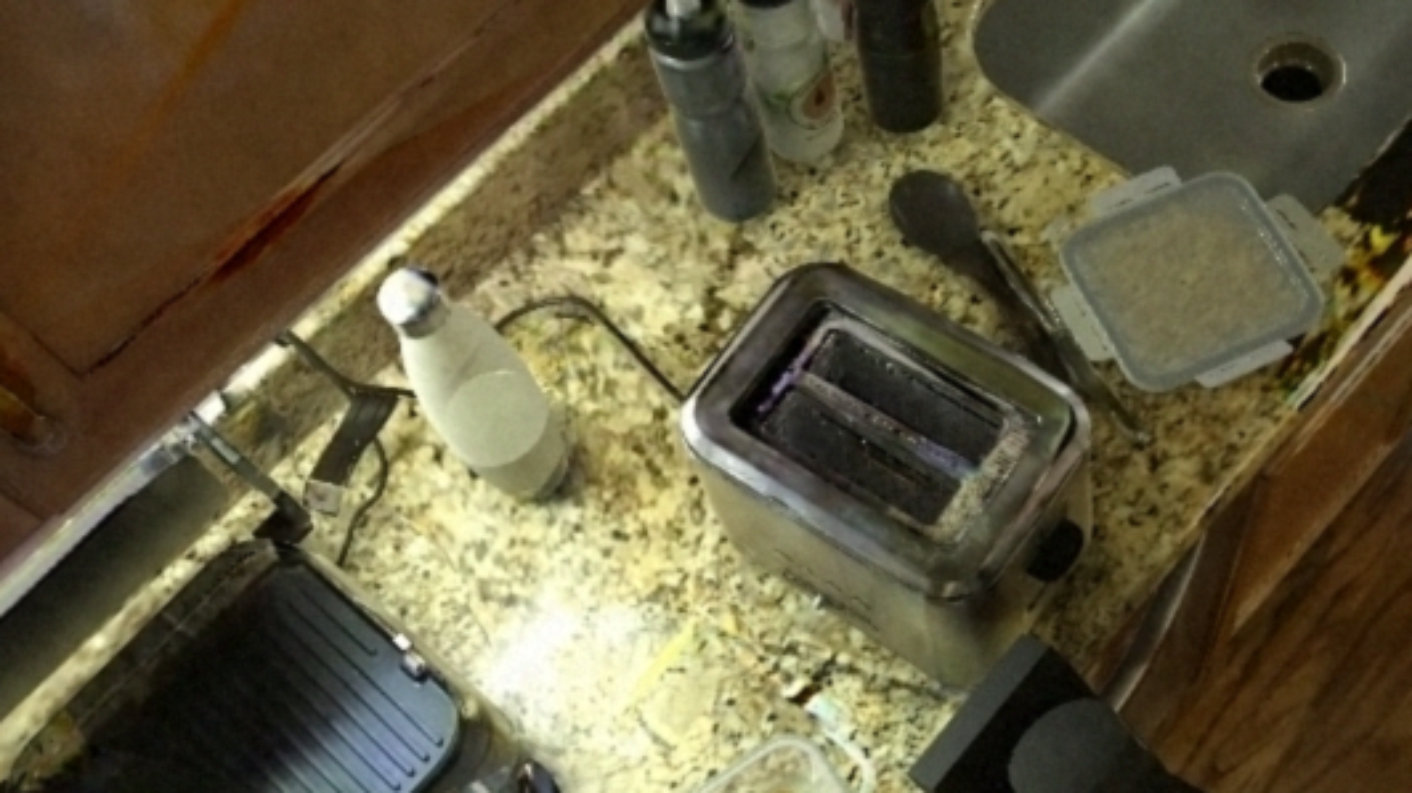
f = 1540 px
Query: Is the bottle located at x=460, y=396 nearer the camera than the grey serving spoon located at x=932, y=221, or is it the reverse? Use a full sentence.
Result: Between the bottle located at x=460, y=396 and the grey serving spoon located at x=932, y=221, the one more in the foreground is the bottle.
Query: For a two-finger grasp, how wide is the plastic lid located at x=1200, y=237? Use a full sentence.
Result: The real width of the plastic lid located at x=1200, y=237 is about 0.19 meters.
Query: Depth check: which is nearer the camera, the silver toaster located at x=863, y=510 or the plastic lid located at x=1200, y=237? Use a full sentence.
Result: Between the silver toaster located at x=863, y=510 and the plastic lid located at x=1200, y=237, the one that comes first in depth is the silver toaster.
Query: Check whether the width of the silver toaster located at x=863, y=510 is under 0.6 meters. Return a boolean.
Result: True
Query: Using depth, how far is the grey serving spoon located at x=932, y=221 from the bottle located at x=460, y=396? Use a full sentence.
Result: Between the grey serving spoon located at x=932, y=221 and the bottle located at x=460, y=396, the distance is 0.46 meters.
